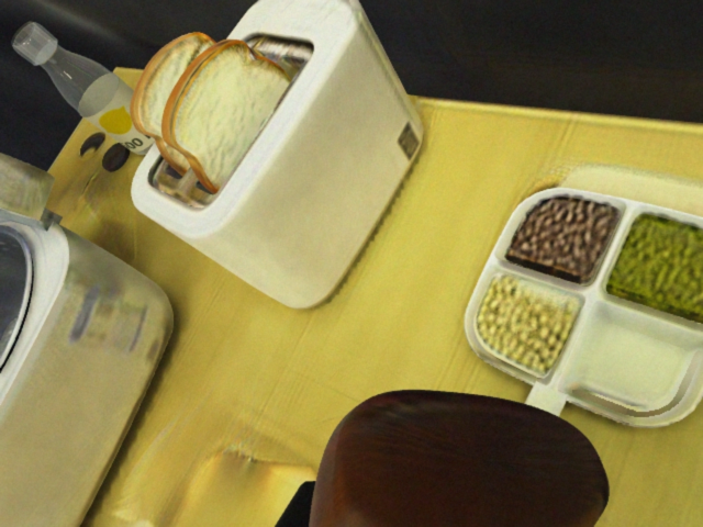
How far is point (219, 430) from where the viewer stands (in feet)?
1.520

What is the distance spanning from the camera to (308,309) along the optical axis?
476 millimetres

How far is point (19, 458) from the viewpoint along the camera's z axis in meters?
0.393

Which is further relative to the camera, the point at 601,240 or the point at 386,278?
the point at 386,278

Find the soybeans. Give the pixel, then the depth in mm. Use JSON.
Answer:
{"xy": [514, 312], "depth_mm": 374}

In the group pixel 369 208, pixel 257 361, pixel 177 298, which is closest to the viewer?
pixel 369 208

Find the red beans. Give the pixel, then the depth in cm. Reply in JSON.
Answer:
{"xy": [576, 227], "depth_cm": 38.4}

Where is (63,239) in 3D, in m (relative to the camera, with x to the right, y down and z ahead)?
(-0.240, -0.020, 0.425)

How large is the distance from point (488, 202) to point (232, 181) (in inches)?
8.63

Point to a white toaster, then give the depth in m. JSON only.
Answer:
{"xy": [369, 134], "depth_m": 0.413}

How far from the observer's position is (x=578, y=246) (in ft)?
1.241

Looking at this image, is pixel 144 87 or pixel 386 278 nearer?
pixel 144 87

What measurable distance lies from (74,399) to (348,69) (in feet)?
1.131

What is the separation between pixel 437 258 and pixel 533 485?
40.0 cm

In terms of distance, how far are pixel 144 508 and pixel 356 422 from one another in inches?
19.62

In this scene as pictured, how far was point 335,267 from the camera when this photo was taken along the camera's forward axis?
1.454ft

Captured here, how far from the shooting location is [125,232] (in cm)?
64.3

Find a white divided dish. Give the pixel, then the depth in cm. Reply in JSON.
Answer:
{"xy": [598, 369], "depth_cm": 34.8}

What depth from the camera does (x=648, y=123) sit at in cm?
40.7

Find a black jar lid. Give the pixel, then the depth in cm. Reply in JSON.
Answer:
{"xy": [114, 159], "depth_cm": 70.8}

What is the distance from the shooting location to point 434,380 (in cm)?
39.7

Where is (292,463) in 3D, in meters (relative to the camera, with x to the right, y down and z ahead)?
(-0.048, 0.165, 0.420)
